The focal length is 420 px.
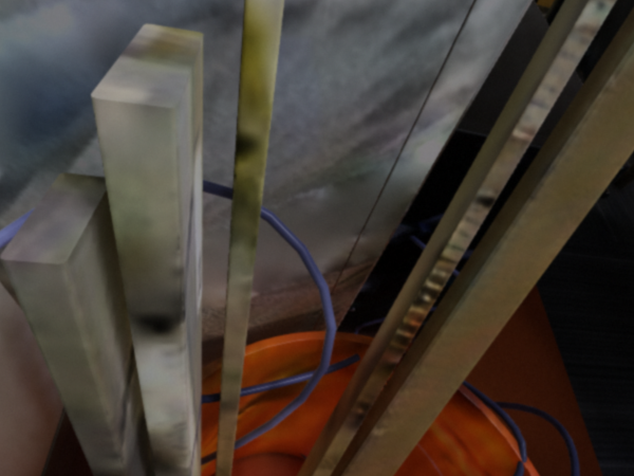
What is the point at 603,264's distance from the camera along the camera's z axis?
0.966m

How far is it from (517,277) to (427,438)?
0.652 feet

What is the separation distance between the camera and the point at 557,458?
68.0 centimetres

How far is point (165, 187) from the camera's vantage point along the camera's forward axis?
0.101 metres

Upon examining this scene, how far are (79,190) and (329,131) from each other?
0.440 feet

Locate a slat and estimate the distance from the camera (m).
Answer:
[258,109], 0.149 m

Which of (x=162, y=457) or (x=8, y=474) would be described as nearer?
(x=162, y=457)

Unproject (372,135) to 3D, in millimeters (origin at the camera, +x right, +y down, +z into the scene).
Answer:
(30, -55, 225)

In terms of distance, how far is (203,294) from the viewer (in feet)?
1.194

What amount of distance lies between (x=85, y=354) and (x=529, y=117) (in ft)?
0.717

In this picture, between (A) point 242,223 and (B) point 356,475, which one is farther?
(B) point 356,475

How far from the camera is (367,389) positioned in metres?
0.275

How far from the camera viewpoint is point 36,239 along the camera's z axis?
10.3 cm

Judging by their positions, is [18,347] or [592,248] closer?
[18,347]

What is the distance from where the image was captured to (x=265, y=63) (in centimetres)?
13.9

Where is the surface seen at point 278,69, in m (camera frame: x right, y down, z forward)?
(-0.018, -0.077, 0.194)

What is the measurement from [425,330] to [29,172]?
0.878 feet

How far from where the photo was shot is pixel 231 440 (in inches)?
11.45
